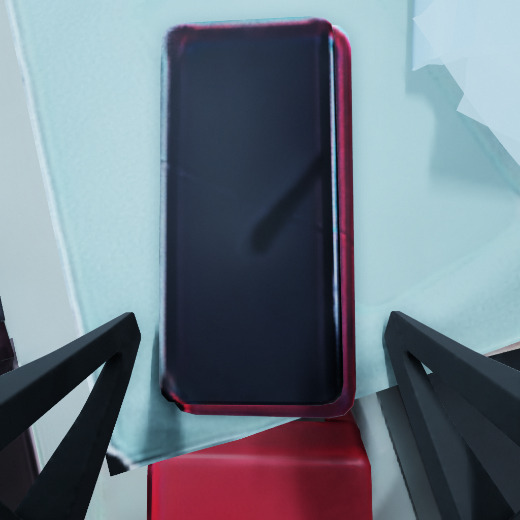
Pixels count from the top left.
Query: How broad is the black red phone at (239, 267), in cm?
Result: roughly 8.4 cm
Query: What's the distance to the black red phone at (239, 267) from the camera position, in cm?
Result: About 11.8 cm from the camera.
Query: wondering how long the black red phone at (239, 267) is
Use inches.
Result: I'd guess 6.7 in.
